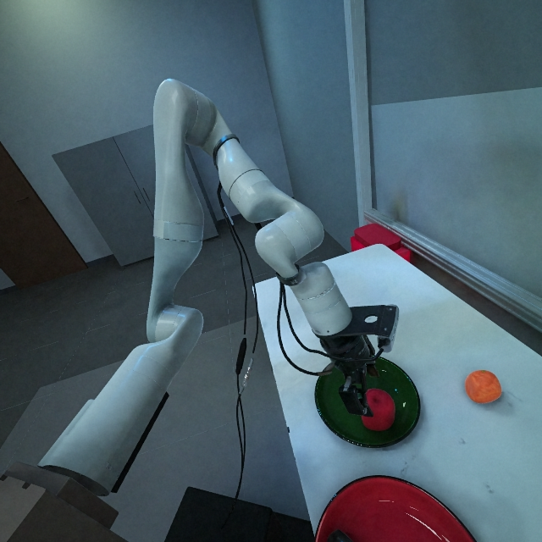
Give the depth of the orange fruit located at x=476, y=386 relative to the camera. (in centimeters) Roughly is fine.
=> It's roughly 55 cm from the lens.
For this image, is the surface at x=539, y=80 less than 100 cm away from the camera?
=> yes
The surface at x=541, y=37 closer than 26 cm to the lens?
=> no
How long would a straight line from the surface at x=541, y=37 to the orange fruit located at x=476, y=386 be, in centimeters? Roughly is fine.
=> roughly 77 cm
What's the distance to the surface at x=363, y=522 from the camera position, in centimeters? Roughly is fine.
=> The camera is 46 cm from the surface at x=363, y=522.
How far from the camera would you say the surface at x=337, y=405 is, in centimeters? Roughly is fine.
=> The surface at x=337, y=405 sits about 64 cm away.
delta depth the surface at x=384, y=431 vs the surface at x=304, y=233, in centimeters? Roughly is fine.
=> Around 18 cm deeper.
